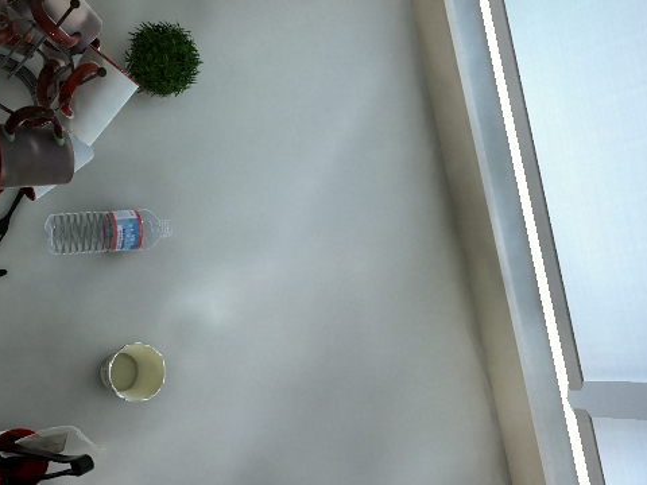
How far does the camera sit from the mug at 34,151? Report lengths in cm.
Answer: It's about 149 cm away.
Tell me how far it is between the black plastic fork at 2,224 and the clear plastic water bottle at 134,235. Report lengths in cm.
Answer: My estimate is 20 cm.
Please tell me the depth of point 274,352 as seen from the camera. Report lengths in cm.
Answer: It's about 193 cm away.
